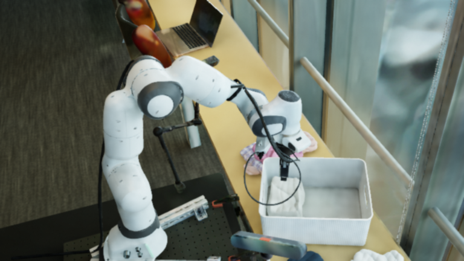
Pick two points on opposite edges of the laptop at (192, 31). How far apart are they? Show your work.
True span ≈ 38.0 cm
Endpoints: (168, 51), (220, 11)
Apparent span = sqrt((220 - 168)^2 + (51 - 11)^2) = 66 px
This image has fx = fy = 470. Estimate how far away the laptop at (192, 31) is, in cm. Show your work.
Depth = focal length * true span / apparent span = 470 * 38.0 / 66 = 270.6 cm
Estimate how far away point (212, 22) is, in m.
2.741
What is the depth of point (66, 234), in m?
1.809
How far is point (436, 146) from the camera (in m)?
1.351
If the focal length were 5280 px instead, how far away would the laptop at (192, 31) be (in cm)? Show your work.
Depth = focal length * true span / apparent span = 5280 * 38.0 / 66 = 3040.0 cm
